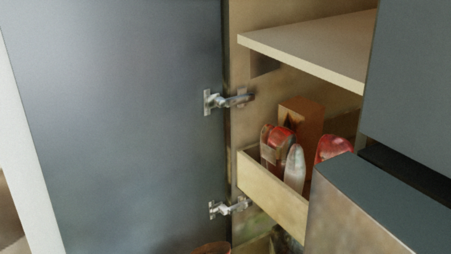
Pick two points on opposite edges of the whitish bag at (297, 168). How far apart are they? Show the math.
True size ≈ 4.4 cm
Endpoints: (285, 167), (305, 170)
Size in pixels = √((305 − 285)² + (170 − 167)²) = 20 px
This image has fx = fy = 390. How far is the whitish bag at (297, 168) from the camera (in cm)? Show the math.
Distance = focal length × true size ÷ size in pixels = 390 × 4.4 ÷ 20 = 85.8 cm
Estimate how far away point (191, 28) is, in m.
0.76
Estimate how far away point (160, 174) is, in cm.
86.7
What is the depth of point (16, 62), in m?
0.63
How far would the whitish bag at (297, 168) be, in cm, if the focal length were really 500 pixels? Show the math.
Distance = focal length × true size ÷ size in pixels = 500 × 4.4 ÷ 20 = 110.0 cm
